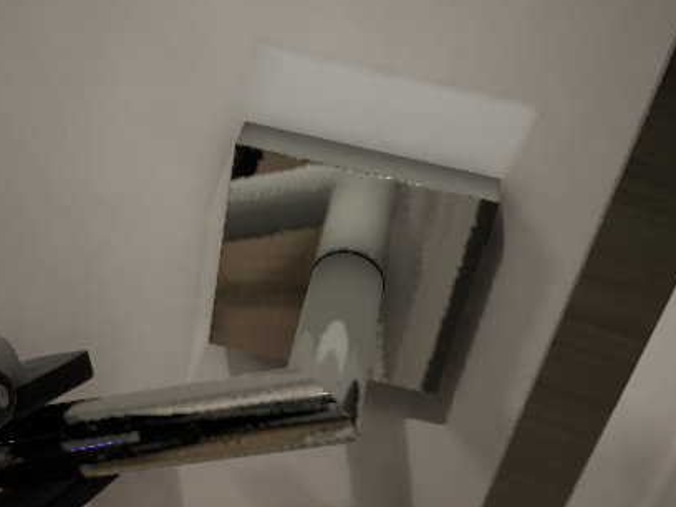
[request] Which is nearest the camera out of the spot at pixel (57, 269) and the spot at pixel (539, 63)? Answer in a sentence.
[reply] Weighing the spot at pixel (57, 269) against the spot at pixel (539, 63) for camera distance, the nearer is the spot at pixel (539, 63).
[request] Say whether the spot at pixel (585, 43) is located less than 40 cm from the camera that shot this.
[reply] yes
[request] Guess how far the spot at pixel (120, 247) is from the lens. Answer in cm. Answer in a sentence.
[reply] Along the camera's viewing axis, the spot at pixel (120, 247) is 28.1 cm out.
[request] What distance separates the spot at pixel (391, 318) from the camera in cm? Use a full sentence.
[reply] The camera's distance to the spot at pixel (391, 318) comes out to 26.8 cm.
